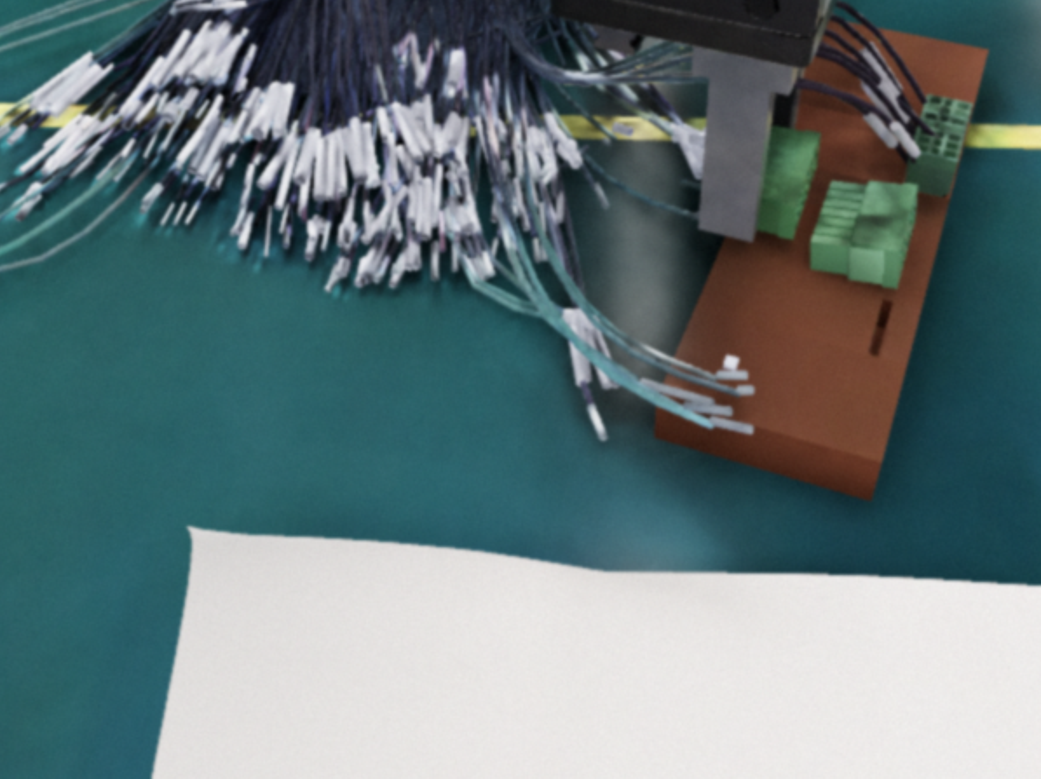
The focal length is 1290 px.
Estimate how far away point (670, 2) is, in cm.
20.1
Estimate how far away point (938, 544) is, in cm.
27.8
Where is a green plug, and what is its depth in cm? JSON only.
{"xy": [846, 241], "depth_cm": 30.8}
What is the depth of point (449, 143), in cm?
35.4
